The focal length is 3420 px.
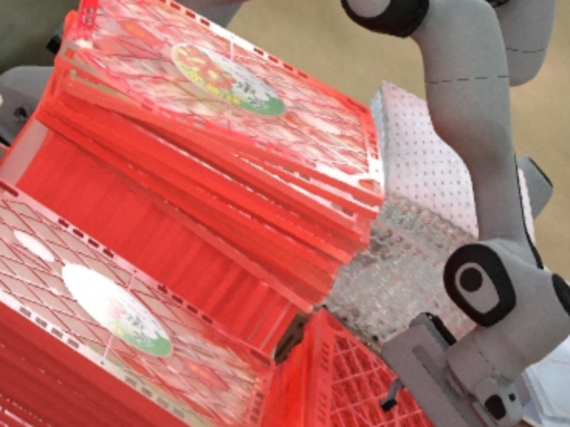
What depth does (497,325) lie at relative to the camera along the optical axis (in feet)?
14.600

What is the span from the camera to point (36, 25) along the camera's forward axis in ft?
17.495

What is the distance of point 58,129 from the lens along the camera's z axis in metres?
4.158

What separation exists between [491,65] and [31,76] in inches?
26.86

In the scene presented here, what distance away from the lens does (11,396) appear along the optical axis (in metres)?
3.964

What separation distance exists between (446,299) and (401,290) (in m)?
0.064

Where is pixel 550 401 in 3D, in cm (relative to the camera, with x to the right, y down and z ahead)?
(37.2, 26.4, 481.4)

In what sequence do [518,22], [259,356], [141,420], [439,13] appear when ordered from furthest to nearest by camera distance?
1. [518,22]
2. [439,13]
3. [259,356]
4. [141,420]

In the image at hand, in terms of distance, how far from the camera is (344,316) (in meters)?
4.701

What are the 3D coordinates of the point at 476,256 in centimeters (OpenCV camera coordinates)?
(24.8, 5.5, 444.9)

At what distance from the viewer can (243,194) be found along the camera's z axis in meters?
4.148

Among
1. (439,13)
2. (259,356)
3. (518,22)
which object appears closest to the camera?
(259,356)

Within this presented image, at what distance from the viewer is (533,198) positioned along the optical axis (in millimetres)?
5279

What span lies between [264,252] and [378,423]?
0.483 meters

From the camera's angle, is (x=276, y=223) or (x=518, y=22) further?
(x=518, y=22)

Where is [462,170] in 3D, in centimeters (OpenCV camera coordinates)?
(25.0, -6.0, 484.3)

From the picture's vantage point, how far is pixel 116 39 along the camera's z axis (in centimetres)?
421.4

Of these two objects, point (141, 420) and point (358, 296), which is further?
point (358, 296)

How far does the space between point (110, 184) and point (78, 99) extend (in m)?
0.144

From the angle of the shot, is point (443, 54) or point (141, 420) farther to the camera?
point (443, 54)

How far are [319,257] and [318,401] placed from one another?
0.279 meters

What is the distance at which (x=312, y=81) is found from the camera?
4.391 metres

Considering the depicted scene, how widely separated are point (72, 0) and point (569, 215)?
1455 mm
